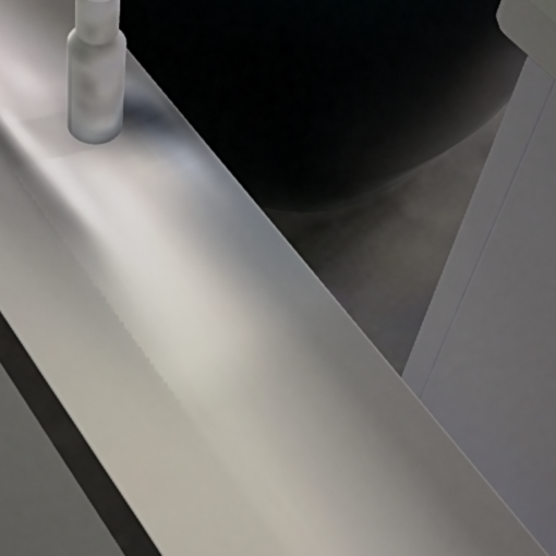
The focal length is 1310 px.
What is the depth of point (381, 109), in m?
1.167
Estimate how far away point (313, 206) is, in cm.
142.1
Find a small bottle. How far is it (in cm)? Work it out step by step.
Pixel: (97, 19)
Opposite edges: (66, 58), (125, 58)
Size in the image = 125 − 66 = 59 px
True size ≈ 3.7 cm
Distance from the camera = focal length × true size ÷ size in the image = 1310 × 3.7 ÷ 59 = 82.2 cm
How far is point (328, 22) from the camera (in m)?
1.027
